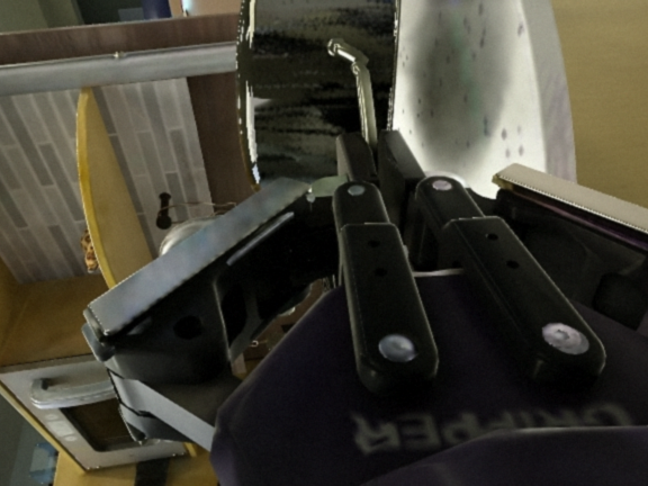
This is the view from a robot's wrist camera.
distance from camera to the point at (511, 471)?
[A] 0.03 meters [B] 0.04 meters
[B]
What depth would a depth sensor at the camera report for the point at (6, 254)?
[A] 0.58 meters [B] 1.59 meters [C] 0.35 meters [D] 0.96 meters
[A]
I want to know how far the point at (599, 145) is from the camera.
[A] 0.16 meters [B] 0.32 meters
[B]
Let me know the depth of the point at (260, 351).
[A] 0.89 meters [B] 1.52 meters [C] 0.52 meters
[A]
